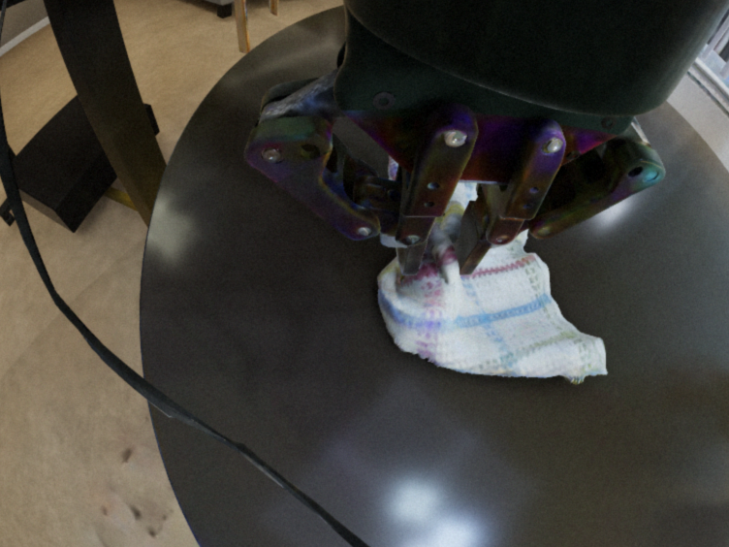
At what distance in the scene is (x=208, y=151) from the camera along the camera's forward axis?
0.719 feet

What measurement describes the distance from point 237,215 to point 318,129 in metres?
0.135

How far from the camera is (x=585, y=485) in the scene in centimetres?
15.0

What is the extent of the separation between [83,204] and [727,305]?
1.434m

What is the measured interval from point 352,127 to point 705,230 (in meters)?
0.473

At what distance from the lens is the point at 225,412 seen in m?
0.148

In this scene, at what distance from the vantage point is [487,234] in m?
0.124

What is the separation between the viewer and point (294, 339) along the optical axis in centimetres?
17.0

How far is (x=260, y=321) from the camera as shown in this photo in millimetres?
172

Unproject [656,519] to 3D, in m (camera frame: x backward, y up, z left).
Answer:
(-0.137, -0.181, -0.215)

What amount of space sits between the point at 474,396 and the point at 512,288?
6.9 centimetres

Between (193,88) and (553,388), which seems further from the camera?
(193,88)

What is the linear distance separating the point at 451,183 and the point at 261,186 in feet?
0.510

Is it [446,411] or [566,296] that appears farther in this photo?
[566,296]

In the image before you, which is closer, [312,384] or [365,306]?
[312,384]

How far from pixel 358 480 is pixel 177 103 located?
1.684 meters

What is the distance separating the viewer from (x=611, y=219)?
25.2cm

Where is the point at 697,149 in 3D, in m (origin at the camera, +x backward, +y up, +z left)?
(-0.422, 0.251, -0.673)

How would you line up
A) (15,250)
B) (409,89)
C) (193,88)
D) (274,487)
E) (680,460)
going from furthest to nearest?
(193,88) > (15,250) > (680,460) > (274,487) > (409,89)

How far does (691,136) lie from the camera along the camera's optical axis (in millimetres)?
448

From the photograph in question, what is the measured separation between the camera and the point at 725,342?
0.217 meters

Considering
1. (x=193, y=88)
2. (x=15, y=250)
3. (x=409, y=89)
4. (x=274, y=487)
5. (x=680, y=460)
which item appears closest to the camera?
(x=409, y=89)

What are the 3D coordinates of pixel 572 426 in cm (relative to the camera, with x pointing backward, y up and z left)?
(-16.7, -9.3, -12.6)
